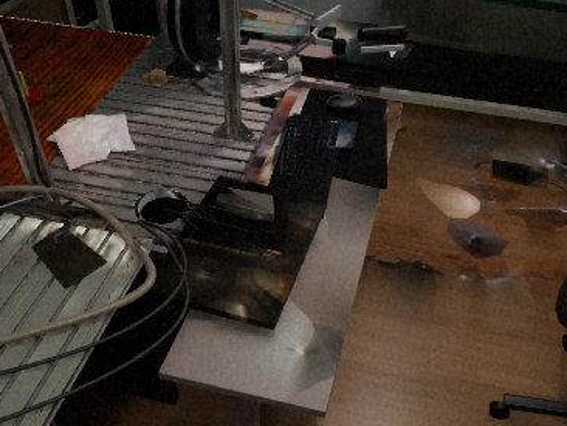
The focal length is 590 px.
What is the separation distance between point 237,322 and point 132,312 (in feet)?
1.432

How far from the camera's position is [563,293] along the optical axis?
4.141 feet

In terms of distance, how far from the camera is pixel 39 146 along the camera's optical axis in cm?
101.0

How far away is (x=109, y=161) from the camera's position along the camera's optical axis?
127.2 cm

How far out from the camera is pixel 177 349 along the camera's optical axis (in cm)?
92.6

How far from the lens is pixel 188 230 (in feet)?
3.566

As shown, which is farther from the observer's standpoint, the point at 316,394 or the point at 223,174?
the point at 223,174

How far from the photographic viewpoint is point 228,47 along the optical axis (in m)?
1.199

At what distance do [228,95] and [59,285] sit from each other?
1.821 ft

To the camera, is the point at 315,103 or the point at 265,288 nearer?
the point at 265,288

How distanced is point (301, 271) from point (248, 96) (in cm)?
57.7

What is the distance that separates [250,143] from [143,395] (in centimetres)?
74.1

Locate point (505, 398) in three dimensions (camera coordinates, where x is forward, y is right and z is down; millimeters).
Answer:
(1562, 601, 504)

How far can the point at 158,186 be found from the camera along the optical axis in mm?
1211

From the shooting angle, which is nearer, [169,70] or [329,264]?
[329,264]

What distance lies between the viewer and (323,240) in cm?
111.5

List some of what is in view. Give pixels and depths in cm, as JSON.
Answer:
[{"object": "crumpled white sheets", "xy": [75, 151], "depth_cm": 127.3}, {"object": "hose", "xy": [17, 188], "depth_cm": 103.7}, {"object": "keyboard", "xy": [298, 160], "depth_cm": 128.6}]

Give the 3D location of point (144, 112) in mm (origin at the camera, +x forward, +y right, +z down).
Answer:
(1421, -325, -235)
